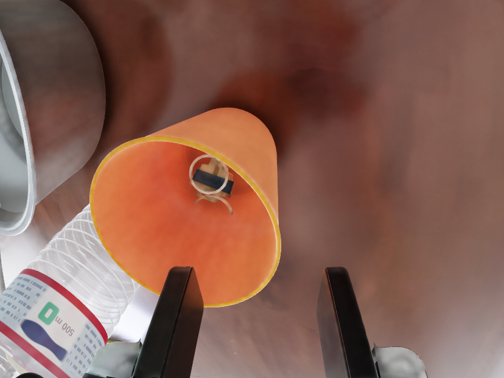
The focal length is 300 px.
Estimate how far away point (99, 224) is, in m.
0.110
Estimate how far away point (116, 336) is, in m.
0.324
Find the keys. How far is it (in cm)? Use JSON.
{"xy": [202, 180], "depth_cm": 16.4}
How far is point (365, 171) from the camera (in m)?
0.171
